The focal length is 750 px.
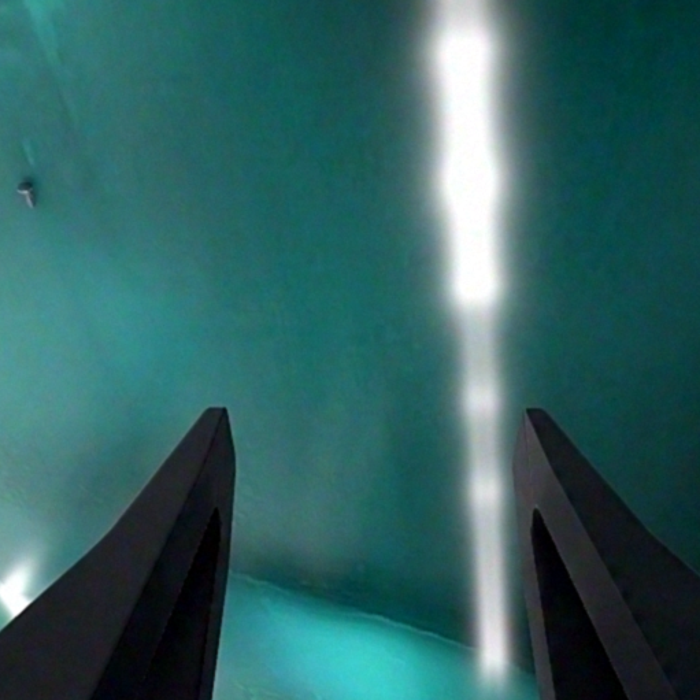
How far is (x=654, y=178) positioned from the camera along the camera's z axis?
16.7 cm

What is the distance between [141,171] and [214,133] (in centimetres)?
2.4

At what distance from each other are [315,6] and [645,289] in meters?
0.103

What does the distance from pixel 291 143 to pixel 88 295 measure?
84 millimetres

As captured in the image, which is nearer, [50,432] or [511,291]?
[511,291]

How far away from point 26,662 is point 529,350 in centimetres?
16.1

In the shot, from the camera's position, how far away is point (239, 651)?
0.359m

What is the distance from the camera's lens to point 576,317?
196mm

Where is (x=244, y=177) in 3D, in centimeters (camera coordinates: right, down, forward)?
(-2.6, -4.3, 18.7)

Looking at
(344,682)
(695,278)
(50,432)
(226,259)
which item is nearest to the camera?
(695,278)

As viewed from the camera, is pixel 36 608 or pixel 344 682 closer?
pixel 36 608

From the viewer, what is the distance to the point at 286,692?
38.0cm

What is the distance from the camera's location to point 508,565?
27.4 cm

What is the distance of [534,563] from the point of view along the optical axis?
10.8cm

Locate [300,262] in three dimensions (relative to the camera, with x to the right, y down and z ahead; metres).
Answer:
(-0.013, -0.023, 0.201)

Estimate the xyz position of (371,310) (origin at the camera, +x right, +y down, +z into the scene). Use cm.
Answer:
(0.6, -1.1, 20.8)

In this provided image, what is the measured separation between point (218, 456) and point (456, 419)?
5.17 inches

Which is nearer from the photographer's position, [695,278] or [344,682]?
[695,278]

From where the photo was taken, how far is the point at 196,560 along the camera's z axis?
109 millimetres

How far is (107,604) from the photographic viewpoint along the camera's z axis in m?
0.074

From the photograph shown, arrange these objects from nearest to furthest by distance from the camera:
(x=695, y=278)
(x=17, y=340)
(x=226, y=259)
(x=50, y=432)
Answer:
(x=695, y=278)
(x=226, y=259)
(x=17, y=340)
(x=50, y=432)

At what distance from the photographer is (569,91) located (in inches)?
6.23

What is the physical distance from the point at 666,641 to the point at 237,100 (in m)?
0.146
